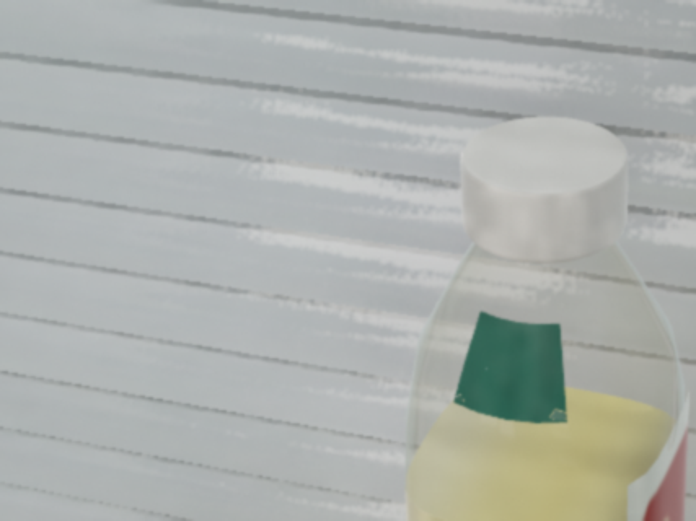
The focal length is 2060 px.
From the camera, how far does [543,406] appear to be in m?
0.44

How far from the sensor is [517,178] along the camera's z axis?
42.6cm

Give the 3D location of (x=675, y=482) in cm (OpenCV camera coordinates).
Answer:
(7.5, 5.1, 47.0)

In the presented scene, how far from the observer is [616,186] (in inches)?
16.84

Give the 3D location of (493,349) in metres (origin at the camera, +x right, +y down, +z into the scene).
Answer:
(0.031, 0.019, 0.438)

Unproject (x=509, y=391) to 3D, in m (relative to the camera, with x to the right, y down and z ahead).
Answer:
(0.034, 0.028, 0.437)

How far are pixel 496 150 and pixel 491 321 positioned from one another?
3.6 cm

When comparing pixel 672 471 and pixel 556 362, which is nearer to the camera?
pixel 556 362

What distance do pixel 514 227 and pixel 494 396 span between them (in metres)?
0.04

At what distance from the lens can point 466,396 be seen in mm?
442

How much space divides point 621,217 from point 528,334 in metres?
0.03

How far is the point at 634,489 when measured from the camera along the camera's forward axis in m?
0.44

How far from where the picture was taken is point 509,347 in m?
0.44

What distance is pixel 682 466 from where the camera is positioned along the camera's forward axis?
474 millimetres

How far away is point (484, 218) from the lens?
0.43 m

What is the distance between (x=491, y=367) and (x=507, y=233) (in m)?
0.03

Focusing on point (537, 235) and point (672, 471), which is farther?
point (672, 471)

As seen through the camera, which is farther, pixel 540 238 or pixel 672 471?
pixel 672 471

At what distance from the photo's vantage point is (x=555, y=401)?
0.43m

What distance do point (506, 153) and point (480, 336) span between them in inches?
1.55

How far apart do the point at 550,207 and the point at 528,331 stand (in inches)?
1.14
